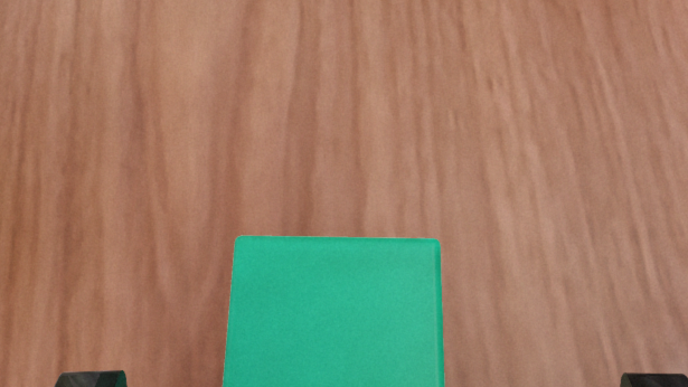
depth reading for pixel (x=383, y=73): 218 mm
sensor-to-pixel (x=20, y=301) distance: 193 mm
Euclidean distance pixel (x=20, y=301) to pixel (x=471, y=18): 120 mm
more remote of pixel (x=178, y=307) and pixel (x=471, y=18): pixel (x=471, y=18)
